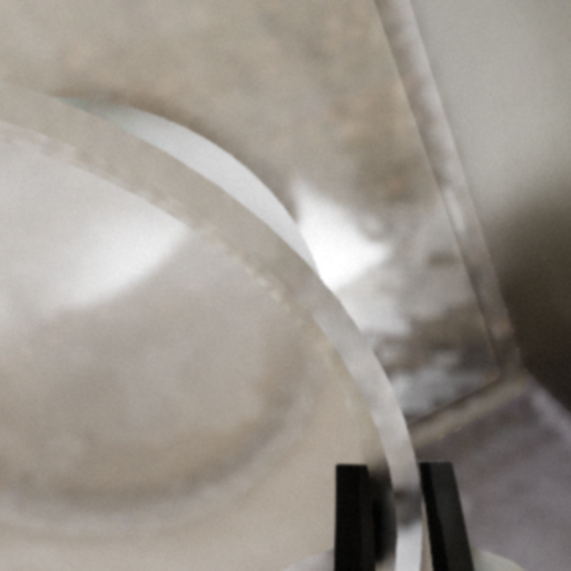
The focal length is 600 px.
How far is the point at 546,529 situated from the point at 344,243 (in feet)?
0.477

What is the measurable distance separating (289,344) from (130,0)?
139 mm

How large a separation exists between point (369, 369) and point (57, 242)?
166mm

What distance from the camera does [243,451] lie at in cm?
26.8

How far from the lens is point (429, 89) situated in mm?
235

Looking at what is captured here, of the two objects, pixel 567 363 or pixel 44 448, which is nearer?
pixel 567 363

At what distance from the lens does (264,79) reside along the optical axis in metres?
0.232

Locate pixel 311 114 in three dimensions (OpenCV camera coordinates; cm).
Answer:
(1.1, -6.7, 23.8)

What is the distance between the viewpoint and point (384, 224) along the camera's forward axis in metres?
0.258

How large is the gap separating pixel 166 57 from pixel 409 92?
93 millimetres

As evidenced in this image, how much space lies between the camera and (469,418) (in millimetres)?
294

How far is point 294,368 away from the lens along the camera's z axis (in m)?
0.257

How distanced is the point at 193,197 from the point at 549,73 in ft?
0.365

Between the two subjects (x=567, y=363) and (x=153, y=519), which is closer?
(x=567, y=363)

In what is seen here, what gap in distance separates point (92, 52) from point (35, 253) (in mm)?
76

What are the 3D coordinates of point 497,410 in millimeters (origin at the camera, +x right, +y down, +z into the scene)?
(108, 64, 290)

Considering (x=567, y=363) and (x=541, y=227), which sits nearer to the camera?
(x=541, y=227)

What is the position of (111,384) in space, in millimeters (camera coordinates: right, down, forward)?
(-71, 41, 258)

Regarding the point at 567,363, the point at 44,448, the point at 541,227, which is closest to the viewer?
the point at 541,227

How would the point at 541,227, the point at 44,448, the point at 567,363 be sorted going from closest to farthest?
the point at 541,227 → the point at 567,363 → the point at 44,448

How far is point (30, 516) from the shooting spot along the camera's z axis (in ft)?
0.871

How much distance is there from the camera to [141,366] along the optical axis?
256 mm

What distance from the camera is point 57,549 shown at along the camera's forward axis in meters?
0.255
